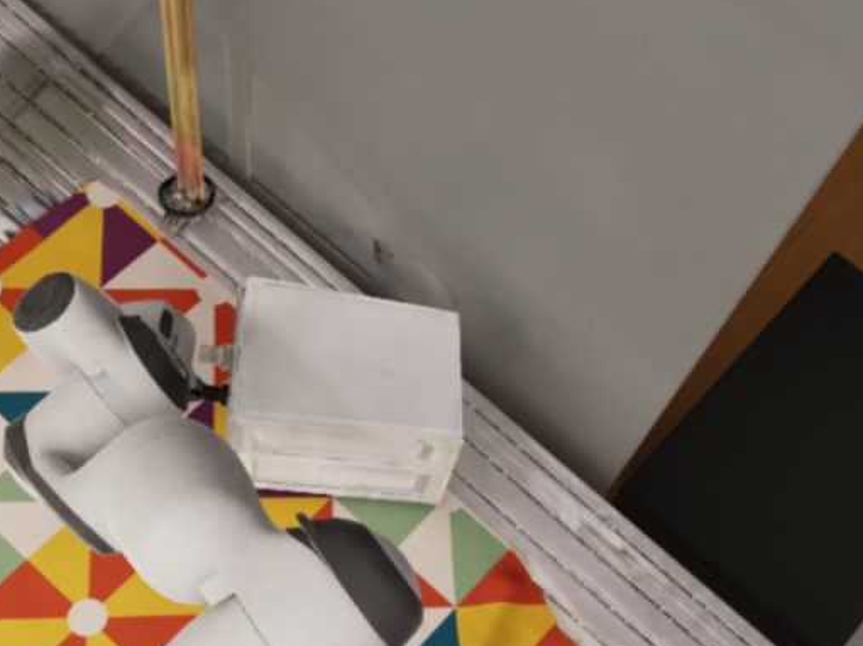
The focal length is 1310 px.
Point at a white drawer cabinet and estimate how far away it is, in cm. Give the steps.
Pixel: (312, 388)
Opposite edges: (228, 379), (461, 400)
Span in the image = √((461 - 228)² + (400 - 379)²) = 234 px
Actual span ≈ 24.2 cm
Distance from the camera = focal length · actual span / span in the image = 1310 · 24.2 / 234 = 135.5 cm
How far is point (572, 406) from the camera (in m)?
1.536
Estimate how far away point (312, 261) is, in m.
1.625
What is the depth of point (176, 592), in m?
0.916
